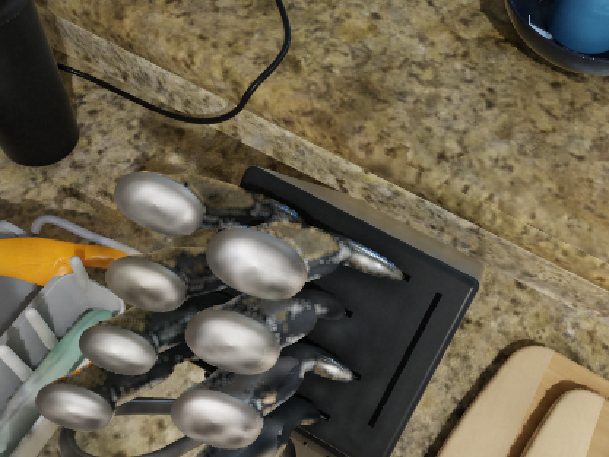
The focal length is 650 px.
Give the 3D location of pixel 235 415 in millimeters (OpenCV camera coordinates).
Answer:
(-22, 59, 207)

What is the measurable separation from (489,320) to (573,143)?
155mm

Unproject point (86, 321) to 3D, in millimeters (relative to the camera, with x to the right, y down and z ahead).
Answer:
(-146, 63, 447)

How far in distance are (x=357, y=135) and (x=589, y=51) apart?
8.09 inches

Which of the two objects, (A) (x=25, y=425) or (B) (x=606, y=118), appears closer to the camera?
(A) (x=25, y=425)

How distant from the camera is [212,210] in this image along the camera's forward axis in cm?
23.8

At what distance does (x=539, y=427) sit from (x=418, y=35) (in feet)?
1.047

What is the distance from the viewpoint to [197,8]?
0.545 meters

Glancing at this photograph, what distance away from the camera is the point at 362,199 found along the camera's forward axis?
0.580 m

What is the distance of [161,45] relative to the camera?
52.9 centimetres

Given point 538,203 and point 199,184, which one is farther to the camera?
point 538,203

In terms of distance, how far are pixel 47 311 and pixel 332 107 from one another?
246 mm

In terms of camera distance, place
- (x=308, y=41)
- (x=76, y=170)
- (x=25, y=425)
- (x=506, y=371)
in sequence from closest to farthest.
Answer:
(x=25, y=425) < (x=506, y=371) < (x=308, y=41) < (x=76, y=170)

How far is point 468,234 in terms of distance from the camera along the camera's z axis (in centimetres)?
53.5

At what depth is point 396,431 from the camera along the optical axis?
313 millimetres

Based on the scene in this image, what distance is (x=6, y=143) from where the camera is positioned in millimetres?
566

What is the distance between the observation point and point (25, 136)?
55.5 centimetres
